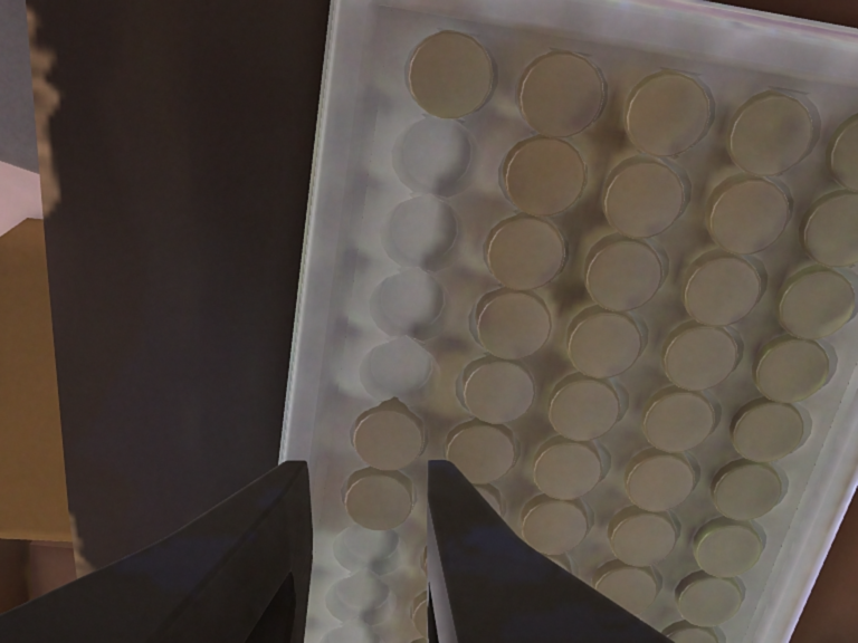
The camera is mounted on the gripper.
Would moving the gripper 6 centimeters in its pointing direction leave it still before the round tan disc? Reply YES or NO. Answer: NO
Horizontal alignment with the surface at (628, 118) requires moving which way, left or right? Answer: right
to point at the surface at (549, 282) how must the gripper move in left right and up down
Report lengths in centimeters. Positive means right and down. Answer: 2.6, -2.0
